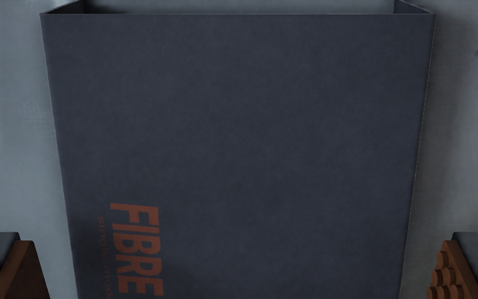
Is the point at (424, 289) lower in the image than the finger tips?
Yes.

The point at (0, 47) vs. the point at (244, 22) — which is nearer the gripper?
The point at (244, 22) is closer.

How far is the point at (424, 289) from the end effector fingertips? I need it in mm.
Roughly 65mm.

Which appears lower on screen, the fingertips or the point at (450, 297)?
In the image, the point at (450, 297) appears lower than the fingertips.

